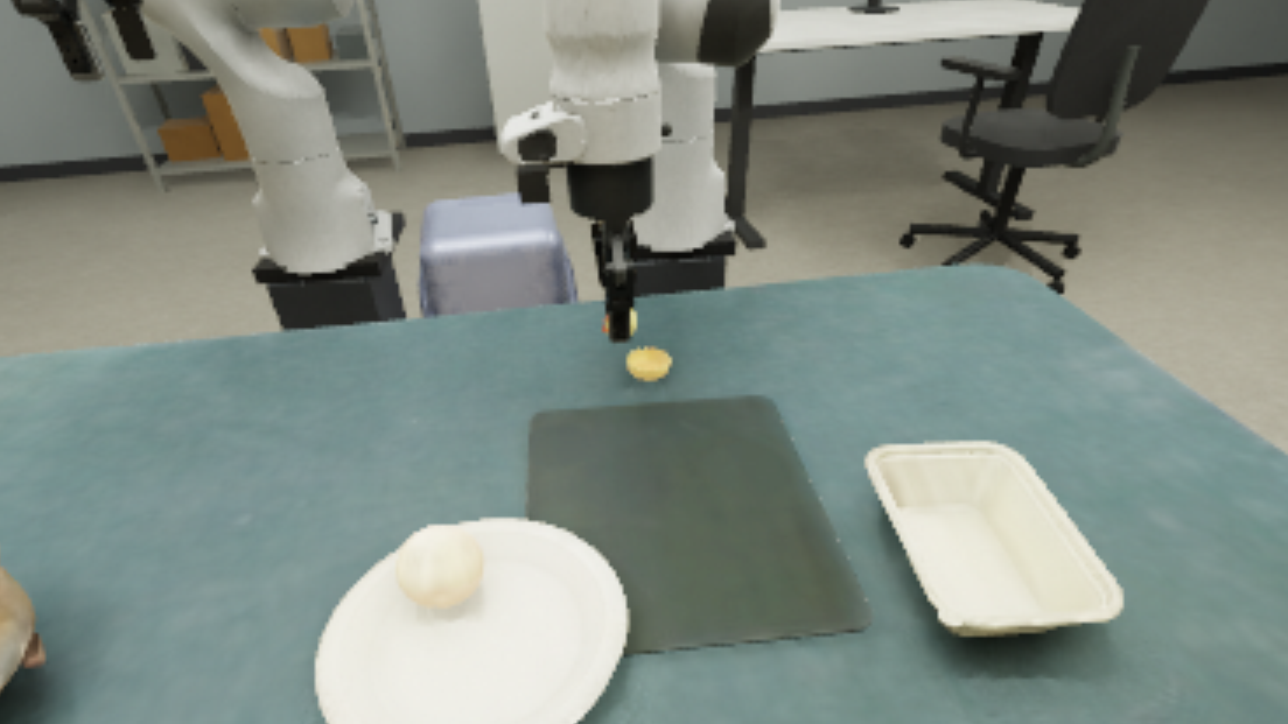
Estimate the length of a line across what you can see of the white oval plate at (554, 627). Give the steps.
Physical size ~ 20.3 cm
Edge pixels: (322, 710), (621, 587)
Size in the image = sqrt((621 - 322)**2 + (710 - 587)**2) = 323 px
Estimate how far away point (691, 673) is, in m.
0.464
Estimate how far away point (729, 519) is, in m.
0.572
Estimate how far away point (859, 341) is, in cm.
79.6
